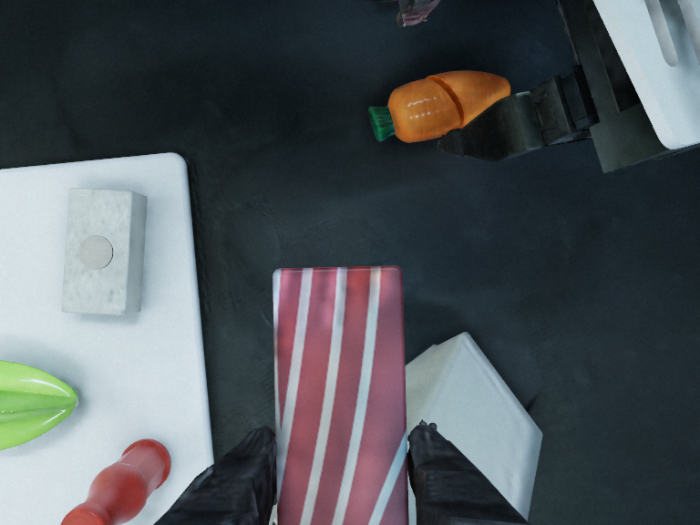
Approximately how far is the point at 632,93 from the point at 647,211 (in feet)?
0.619

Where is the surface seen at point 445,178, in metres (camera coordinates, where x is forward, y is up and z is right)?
(0.299, 0.053, 0.059)

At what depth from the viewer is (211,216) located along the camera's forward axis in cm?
29.8

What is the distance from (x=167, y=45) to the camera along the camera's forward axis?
0.300 meters

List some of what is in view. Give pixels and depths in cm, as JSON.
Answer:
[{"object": "orange carrot", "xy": [412, 101], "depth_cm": 26.5}, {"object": "red bottle", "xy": [146, 464], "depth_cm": 26.5}, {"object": "red striped block", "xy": [349, 395], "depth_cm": 9.4}]

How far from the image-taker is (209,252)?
29.8 cm

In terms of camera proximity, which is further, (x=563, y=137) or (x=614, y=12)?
(x=563, y=137)

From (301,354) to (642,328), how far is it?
0.918 ft

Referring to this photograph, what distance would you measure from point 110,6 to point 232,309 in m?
0.205

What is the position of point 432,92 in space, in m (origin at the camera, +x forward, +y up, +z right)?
(0.265, 0.094, 0.046)

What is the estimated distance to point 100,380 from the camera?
0.952 ft

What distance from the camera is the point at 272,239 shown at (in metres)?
0.298

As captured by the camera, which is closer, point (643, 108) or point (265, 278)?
point (643, 108)

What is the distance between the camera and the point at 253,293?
0.298 m

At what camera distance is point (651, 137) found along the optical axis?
0.132 meters

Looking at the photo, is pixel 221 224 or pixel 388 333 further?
pixel 221 224

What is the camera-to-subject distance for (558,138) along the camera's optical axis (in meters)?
0.155

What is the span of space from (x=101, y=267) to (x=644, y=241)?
0.325 m
